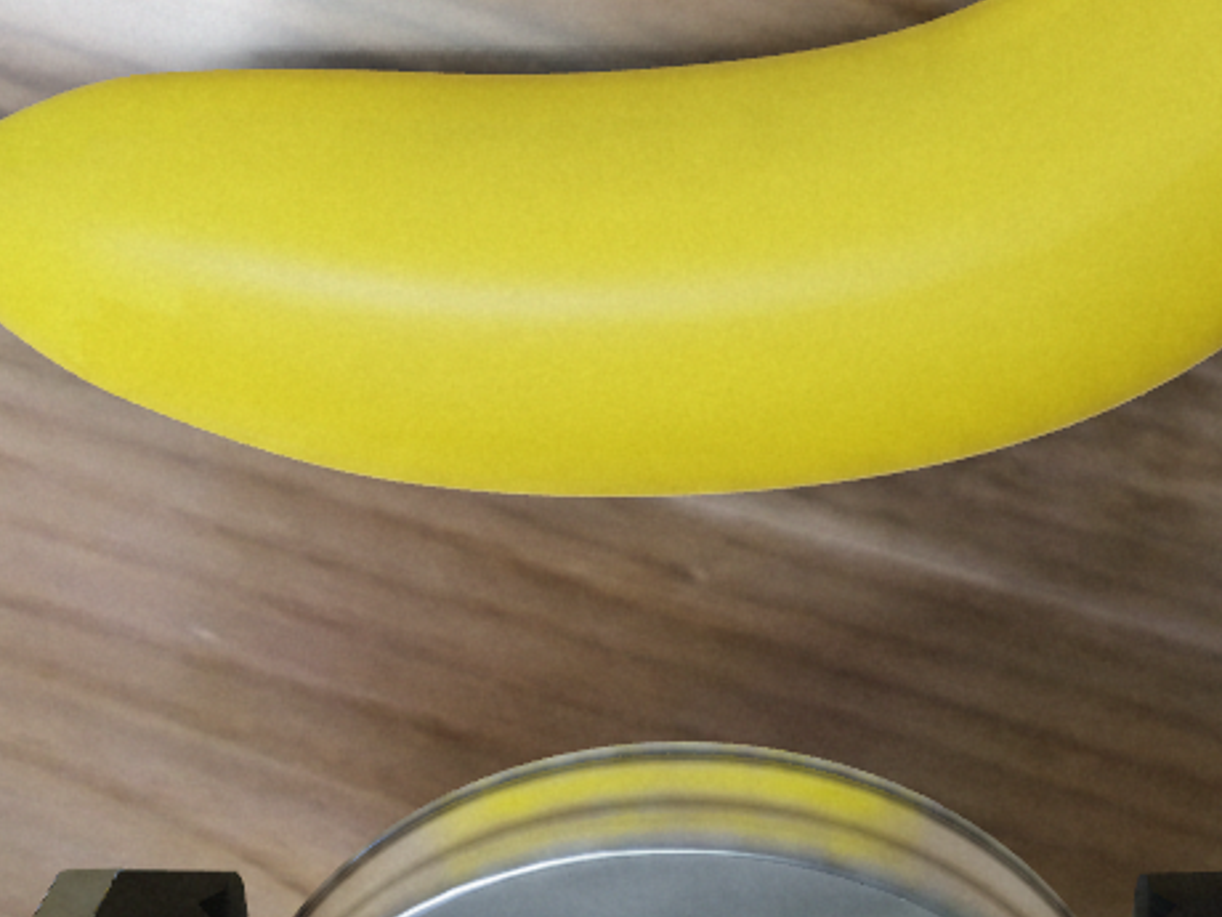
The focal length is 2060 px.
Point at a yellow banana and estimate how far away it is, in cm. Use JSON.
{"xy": [1013, 131], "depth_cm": 18.7}
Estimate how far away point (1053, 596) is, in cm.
24.3
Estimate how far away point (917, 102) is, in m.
0.19
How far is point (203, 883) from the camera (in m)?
0.17
